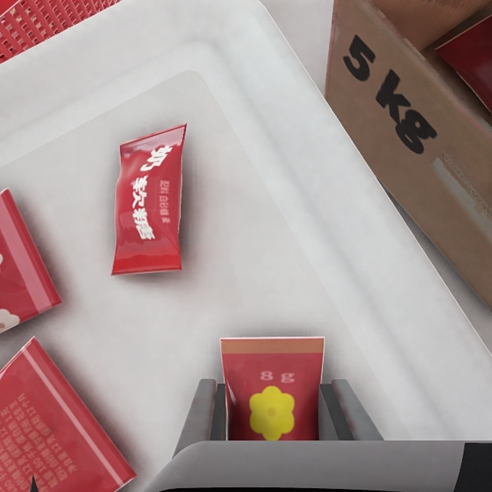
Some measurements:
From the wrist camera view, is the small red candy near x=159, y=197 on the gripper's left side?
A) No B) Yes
B) Yes
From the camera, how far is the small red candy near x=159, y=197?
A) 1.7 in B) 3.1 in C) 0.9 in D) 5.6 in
D) 5.6 in
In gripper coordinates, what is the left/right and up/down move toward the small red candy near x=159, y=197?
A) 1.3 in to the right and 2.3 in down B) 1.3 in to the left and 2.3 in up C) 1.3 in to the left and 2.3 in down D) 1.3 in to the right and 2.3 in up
B) 1.3 in to the left and 2.3 in up
